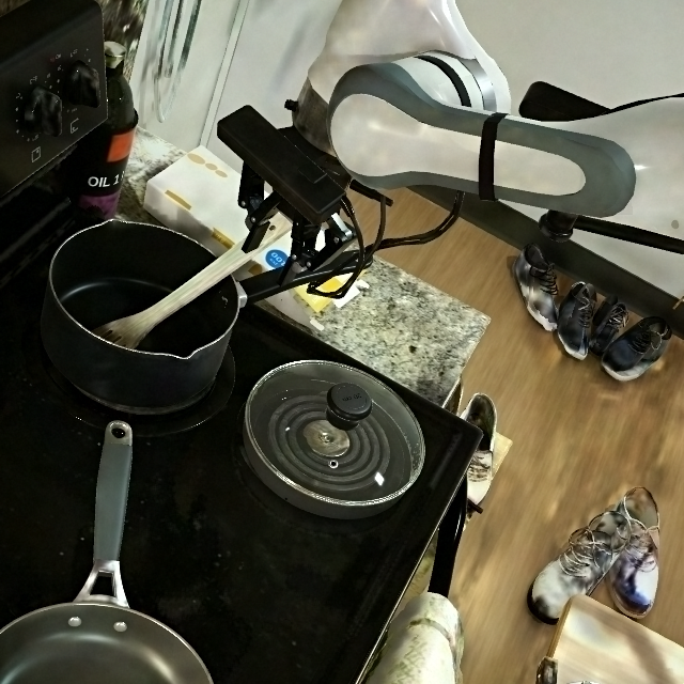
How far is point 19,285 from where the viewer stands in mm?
1405

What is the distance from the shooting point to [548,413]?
2.939 metres

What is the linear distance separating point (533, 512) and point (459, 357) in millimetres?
1141

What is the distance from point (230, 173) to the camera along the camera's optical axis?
1680mm

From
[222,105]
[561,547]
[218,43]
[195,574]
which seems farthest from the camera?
[561,547]

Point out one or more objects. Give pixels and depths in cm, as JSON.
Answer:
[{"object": "glass lid", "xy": [305, 412], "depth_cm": 133.5}, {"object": "sneaker", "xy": [564, 580], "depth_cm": 249.1}, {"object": "dark trainer", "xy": [623, 362], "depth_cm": 309.7}]

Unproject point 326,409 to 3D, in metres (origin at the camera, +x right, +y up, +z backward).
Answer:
(-0.017, -0.074, -1.338)

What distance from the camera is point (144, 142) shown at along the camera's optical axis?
1.758 meters

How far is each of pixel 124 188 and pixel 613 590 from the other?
144.8 cm

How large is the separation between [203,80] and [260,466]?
103.2 cm

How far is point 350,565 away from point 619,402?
190.9cm

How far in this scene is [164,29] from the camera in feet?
5.943

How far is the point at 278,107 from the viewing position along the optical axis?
105.20 inches

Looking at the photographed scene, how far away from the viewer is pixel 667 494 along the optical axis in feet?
9.404

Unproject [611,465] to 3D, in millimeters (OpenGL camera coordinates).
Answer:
(632, -289, -2877)

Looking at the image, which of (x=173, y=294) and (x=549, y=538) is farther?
(x=549, y=538)

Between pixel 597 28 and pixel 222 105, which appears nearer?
pixel 222 105

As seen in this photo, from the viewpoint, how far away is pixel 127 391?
1277mm
